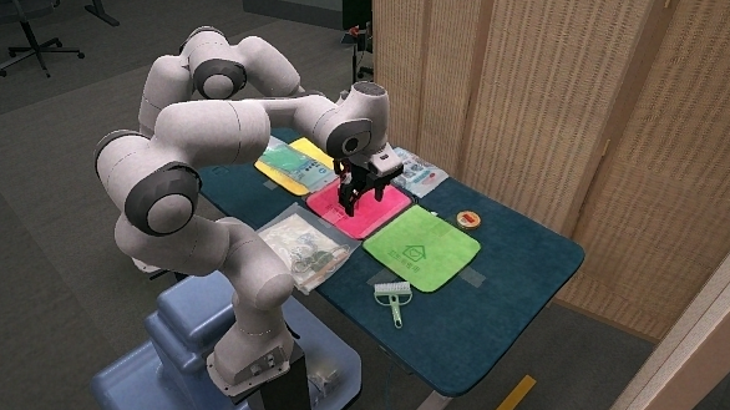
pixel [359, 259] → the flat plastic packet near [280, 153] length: 0.61 metres
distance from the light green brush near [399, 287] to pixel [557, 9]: 0.98 metres
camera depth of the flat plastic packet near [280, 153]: 1.88 metres
